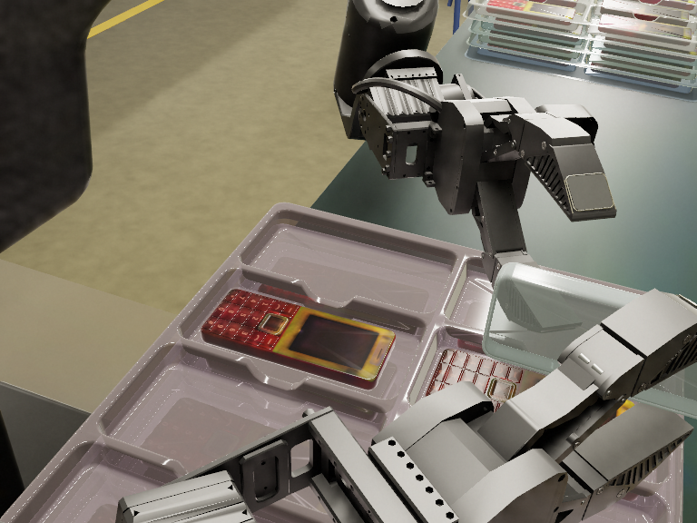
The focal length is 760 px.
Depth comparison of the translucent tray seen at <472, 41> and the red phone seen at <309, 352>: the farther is the translucent tray.
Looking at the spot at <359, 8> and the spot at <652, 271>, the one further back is the spot at <652, 271>.
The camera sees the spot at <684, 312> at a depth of 32.2 cm.
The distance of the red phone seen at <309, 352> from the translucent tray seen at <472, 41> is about 80.5 cm.
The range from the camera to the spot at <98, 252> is 200.4 cm.
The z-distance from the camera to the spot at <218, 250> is 204.3 cm.
